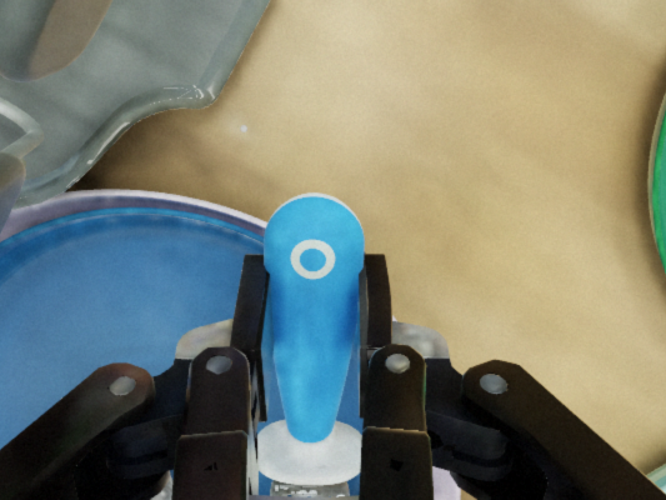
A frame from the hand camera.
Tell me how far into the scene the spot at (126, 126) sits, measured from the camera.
approx. 22.5 cm
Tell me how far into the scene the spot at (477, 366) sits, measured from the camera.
approx. 13.9 cm
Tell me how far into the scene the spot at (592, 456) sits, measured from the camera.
approx. 12.0 cm
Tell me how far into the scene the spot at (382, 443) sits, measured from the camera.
approx. 11.7 cm
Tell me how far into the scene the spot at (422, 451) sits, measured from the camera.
approx. 11.6 cm
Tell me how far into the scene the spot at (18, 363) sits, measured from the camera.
approx. 26.7 cm
